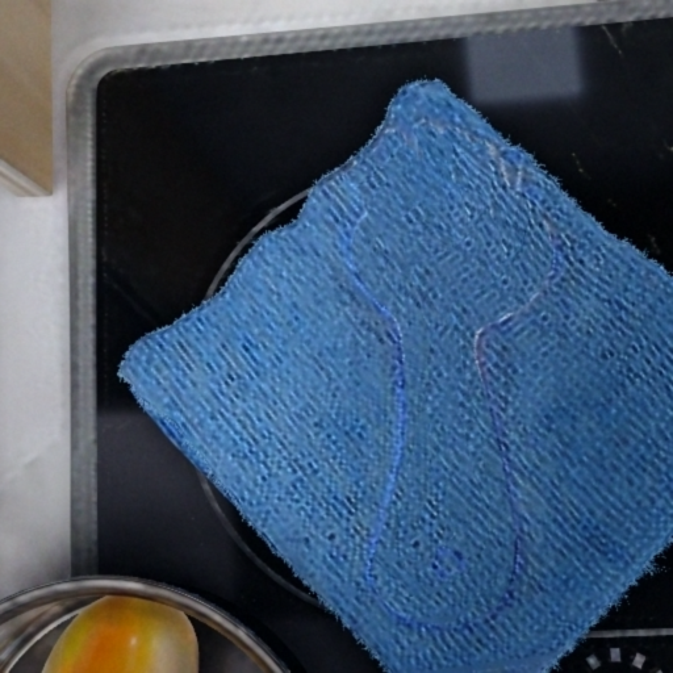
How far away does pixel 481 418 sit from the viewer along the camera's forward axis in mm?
169

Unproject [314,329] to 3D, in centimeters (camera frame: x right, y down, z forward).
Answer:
(-0.5, -0.2, 17.5)

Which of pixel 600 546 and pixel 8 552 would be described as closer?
pixel 600 546

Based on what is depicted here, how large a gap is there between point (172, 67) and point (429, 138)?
0.226 ft

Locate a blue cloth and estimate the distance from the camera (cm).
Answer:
[465,397], 17.0 cm

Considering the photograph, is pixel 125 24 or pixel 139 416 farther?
pixel 125 24

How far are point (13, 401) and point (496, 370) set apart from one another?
118mm

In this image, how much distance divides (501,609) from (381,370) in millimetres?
57

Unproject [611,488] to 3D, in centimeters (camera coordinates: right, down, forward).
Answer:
(5.8, 3.2, 16.2)

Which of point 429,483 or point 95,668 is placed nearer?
point 95,668

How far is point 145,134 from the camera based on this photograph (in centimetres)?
19.3

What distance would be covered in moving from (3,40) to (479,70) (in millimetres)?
112

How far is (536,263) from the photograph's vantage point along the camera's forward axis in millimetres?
173

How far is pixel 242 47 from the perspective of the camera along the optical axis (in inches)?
7.62

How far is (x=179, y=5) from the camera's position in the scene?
0.202 metres

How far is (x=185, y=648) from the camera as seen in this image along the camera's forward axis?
0.510 ft

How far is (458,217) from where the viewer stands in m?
0.176

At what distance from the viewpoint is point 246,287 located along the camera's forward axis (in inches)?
7.01
